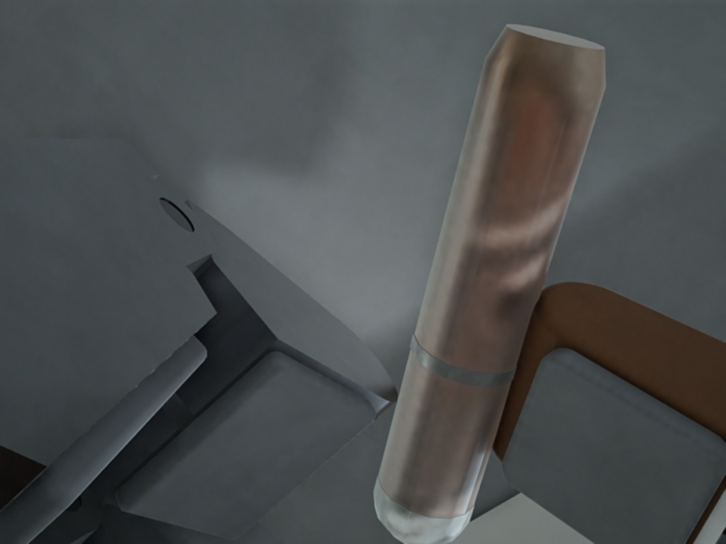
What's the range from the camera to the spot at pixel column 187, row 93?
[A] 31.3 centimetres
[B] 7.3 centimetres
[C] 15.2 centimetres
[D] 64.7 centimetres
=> [C]
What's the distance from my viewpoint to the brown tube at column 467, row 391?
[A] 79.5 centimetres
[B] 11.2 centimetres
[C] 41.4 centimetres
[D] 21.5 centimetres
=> [B]
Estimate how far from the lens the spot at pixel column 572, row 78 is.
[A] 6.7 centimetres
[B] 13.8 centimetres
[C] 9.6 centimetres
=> [C]
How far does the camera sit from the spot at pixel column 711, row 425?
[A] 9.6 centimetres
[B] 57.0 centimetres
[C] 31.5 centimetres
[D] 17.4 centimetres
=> [A]
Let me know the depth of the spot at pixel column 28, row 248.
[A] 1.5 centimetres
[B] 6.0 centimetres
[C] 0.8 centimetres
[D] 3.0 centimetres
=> [B]
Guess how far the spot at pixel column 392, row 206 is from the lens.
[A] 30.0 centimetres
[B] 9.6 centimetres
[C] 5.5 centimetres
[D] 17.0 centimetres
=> [D]
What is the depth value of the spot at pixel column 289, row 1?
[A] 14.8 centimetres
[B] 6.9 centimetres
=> [A]
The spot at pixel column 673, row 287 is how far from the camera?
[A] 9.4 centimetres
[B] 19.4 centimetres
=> [B]
